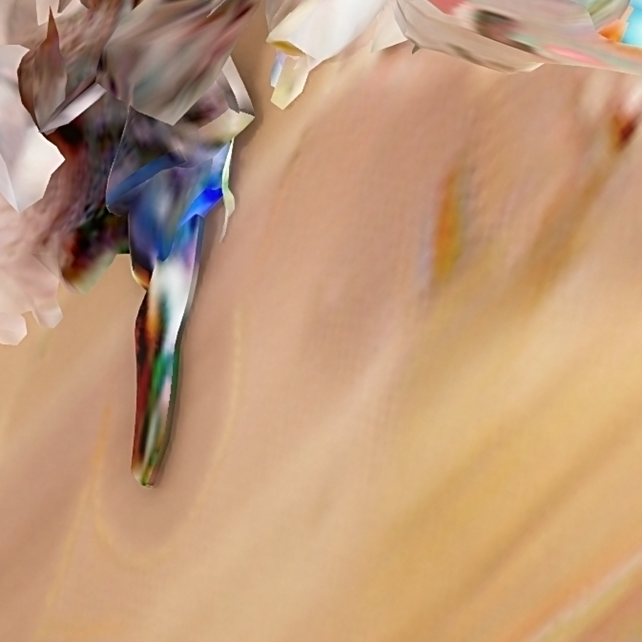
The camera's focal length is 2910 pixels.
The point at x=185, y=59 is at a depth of 60.7 cm.
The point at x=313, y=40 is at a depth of 59.4 cm.
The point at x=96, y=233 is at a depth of 63.4 cm.
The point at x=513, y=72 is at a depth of 49.4 cm.
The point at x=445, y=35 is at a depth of 48.2 cm.
